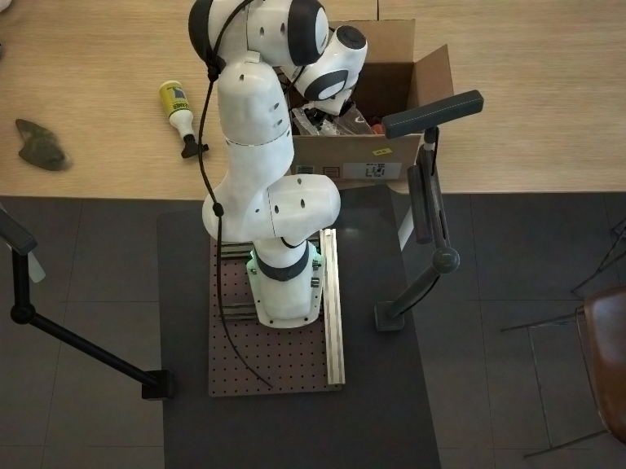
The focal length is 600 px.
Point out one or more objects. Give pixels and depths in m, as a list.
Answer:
- brown chair (608, 309): 1.810 m

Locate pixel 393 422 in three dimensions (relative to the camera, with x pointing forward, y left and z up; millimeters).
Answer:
(1350, -180, -421)

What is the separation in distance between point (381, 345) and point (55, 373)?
1757 mm

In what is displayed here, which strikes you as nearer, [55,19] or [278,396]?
[278,396]

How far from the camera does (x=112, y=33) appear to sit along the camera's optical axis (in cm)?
191.8

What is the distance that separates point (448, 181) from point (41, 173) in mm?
1169

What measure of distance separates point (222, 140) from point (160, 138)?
182 mm

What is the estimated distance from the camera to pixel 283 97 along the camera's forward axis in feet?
3.073

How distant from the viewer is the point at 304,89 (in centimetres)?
129.5

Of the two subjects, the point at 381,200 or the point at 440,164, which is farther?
the point at 440,164

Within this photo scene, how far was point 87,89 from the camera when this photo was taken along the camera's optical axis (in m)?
1.846

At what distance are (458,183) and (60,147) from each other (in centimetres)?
116.0

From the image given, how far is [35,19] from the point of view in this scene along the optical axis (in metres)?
1.948

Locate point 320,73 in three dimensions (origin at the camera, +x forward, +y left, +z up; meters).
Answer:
(1.275, -0.016, 0.341)

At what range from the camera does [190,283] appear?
148.2 centimetres

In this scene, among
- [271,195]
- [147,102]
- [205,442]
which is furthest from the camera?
[147,102]

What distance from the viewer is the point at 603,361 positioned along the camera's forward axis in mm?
1753

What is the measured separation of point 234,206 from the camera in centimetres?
104.6
